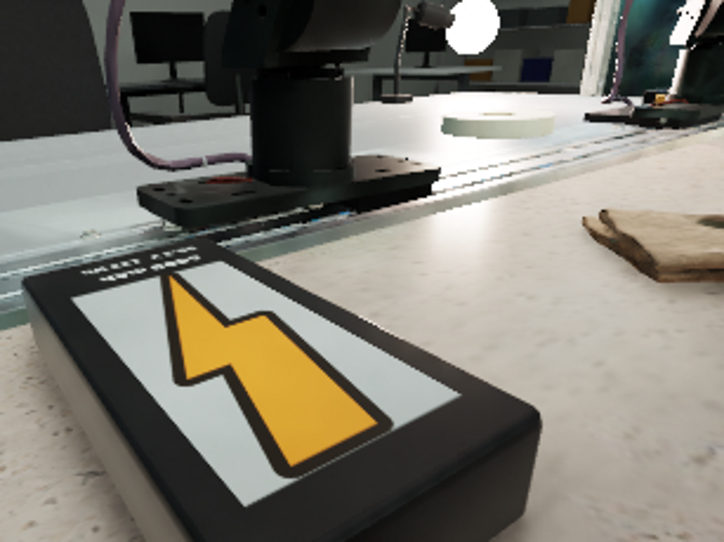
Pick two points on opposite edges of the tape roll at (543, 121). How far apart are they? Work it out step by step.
Physical size ≈ 11.7 cm
Opposite edges: (441, 123), (553, 123)
Size in pixels = 553 - 441 = 112 px
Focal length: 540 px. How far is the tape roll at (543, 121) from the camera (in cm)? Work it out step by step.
Depth = focal length * physical size / size in pixels = 540 * 11.7 / 112 = 56.4 cm
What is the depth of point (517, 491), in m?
0.109
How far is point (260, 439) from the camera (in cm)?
10.2
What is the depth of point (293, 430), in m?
0.104
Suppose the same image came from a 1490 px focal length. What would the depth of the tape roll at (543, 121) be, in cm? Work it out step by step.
Depth = focal length * physical size / size in pixels = 1490 * 11.7 / 112 = 155.7 cm
